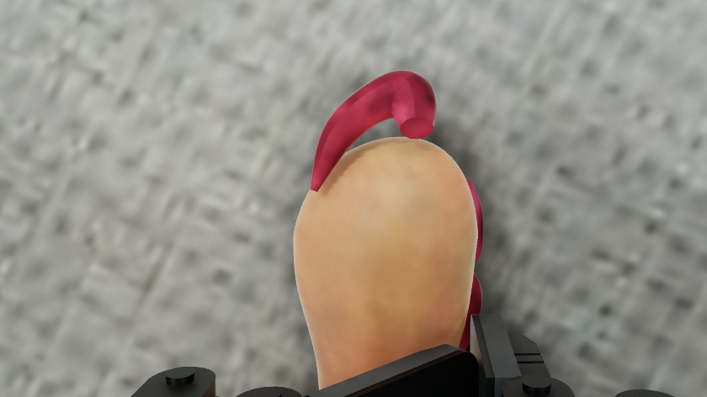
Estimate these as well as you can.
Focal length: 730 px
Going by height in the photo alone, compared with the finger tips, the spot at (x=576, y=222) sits higher.
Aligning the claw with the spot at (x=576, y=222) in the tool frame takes 3 cm to the right and 3 cm up.
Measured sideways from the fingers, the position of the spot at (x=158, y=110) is 7 cm to the left.
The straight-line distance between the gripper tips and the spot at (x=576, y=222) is 4 cm.
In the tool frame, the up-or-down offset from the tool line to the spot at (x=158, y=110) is 6 cm up.
